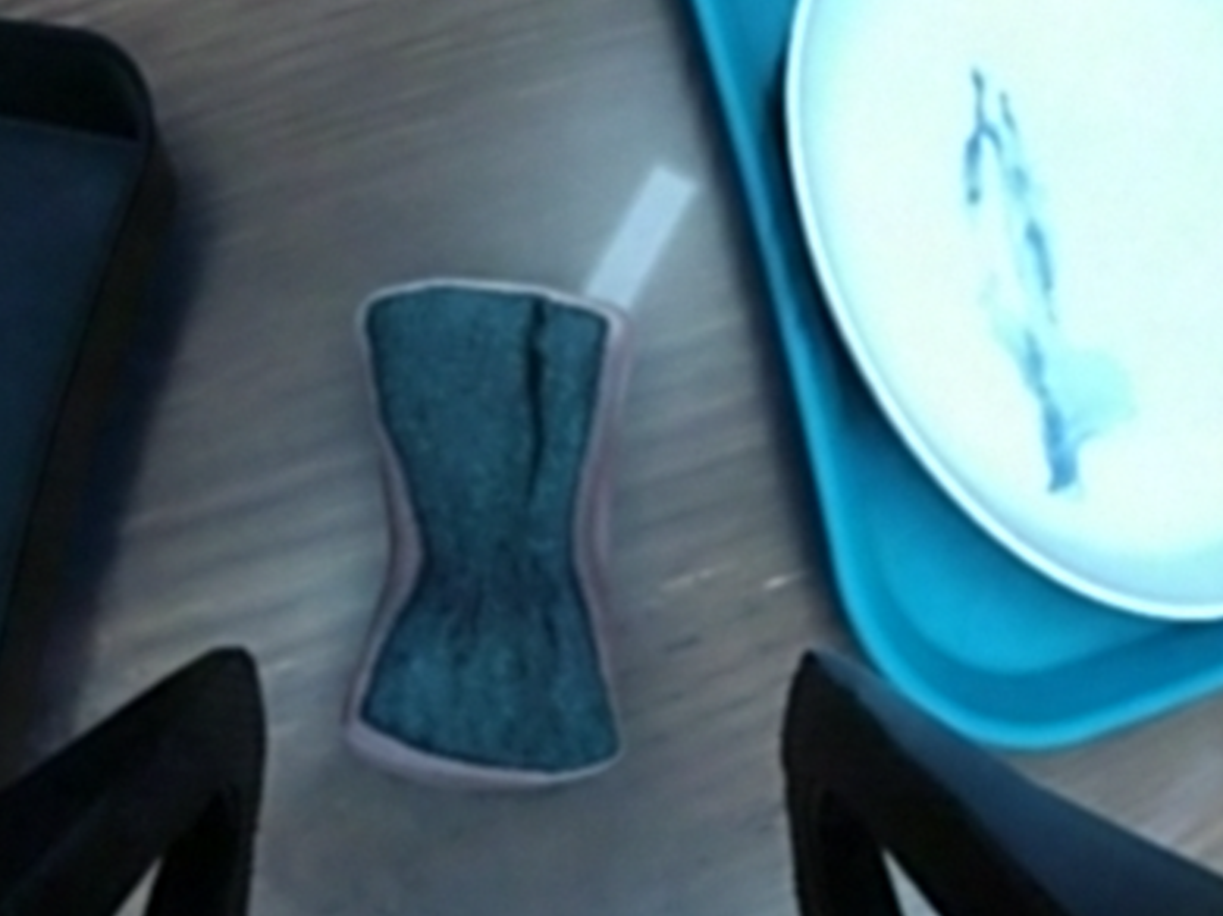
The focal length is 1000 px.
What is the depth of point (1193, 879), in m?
0.048
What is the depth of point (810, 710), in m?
0.090
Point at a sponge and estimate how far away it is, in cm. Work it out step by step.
Location: (465, 666)
Endpoints: (480, 787), (492, 282)
Size in the image = sqrt((492 - 480)^2 + (787 - 282)^2) = 505 px
Actual size: about 9.4 cm
Depth = focal length * actual size / size in the image = 1000 * 9.4 / 505 = 18.6 cm
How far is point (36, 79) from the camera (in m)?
0.181
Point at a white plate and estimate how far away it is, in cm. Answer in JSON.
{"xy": [1064, 252], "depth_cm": 19.6}
